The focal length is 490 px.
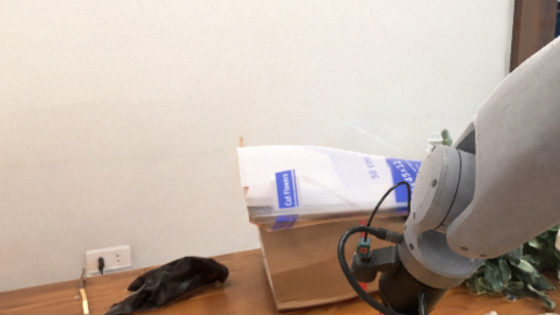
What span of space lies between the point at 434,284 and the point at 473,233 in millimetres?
106

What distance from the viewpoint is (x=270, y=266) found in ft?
2.461

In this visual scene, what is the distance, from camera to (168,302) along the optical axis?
0.828m

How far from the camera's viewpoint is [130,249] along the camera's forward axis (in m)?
1.576

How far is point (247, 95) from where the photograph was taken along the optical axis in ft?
5.034

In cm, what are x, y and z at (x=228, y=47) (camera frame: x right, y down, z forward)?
(-15.4, -33.4, 148.3)

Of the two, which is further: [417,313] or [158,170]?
[158,170]

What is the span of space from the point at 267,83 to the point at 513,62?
35.69 inches

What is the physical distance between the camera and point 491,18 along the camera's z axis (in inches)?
65.30

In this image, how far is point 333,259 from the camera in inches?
30.20

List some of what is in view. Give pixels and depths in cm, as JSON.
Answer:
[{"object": "grey-brown cord", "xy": [81, 286], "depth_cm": 88.6}, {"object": "crumpled black cloth", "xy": [155, 282], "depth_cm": 83.0}]

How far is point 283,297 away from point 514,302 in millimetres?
373

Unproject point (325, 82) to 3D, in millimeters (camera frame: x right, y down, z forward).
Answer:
(149, -246, 1580)

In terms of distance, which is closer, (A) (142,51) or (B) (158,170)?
(A) (142,51)

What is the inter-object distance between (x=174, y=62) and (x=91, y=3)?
264 millimetres

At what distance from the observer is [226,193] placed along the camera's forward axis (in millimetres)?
1601

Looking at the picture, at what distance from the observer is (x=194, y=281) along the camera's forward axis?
0.851 meters
